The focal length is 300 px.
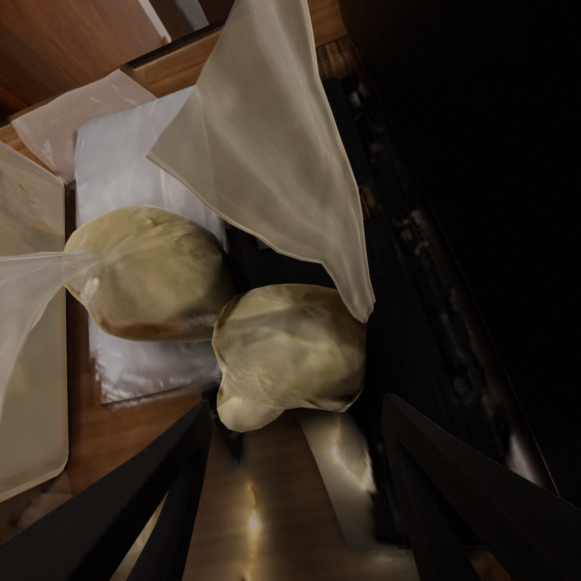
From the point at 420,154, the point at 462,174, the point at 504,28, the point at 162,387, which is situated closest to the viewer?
the point at 504,28

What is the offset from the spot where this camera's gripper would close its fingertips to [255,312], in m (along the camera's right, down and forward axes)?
(-0.015, -0.035, 0.005)

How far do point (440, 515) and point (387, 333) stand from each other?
7.8 cm

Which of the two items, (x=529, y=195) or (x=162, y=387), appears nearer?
(x=529, y=195)

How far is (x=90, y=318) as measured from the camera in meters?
0.18

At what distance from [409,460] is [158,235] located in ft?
0.42

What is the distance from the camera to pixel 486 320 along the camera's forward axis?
0.12 metres

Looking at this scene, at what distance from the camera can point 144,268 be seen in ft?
0.41

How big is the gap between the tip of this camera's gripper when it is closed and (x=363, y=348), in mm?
34

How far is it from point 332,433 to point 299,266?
0.09 metres

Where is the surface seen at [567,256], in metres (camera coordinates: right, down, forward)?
(0.067, -0.008, 0.072)

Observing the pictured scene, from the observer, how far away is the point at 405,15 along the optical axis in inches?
4.30

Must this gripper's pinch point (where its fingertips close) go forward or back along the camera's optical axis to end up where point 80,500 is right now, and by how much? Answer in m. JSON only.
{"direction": "back", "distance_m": 0.051}

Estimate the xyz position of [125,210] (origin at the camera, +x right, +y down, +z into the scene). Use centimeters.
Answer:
(-7.9, -3.8, 14.4)

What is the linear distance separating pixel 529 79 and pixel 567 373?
77 mm

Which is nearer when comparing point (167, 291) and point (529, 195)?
point (529, 195)

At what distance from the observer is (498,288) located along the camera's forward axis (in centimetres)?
10.7

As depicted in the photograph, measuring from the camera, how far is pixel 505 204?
3.52 inches

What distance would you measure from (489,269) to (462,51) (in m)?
0.07

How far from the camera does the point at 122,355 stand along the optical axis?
174 mm

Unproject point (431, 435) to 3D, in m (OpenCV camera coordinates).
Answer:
(0.035, 0.036, 0.074)

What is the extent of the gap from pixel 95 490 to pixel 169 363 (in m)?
0.11

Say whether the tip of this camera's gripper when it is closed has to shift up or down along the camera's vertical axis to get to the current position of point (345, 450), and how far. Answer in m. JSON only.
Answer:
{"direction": "down", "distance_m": 0.033}

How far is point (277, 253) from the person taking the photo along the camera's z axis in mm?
168

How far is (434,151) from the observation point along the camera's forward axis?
0.12 m

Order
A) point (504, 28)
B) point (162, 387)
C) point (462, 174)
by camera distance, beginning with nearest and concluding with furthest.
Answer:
point (504, 28)
point (462, 174)
point (162, 387)

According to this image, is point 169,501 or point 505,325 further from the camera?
point 505,325
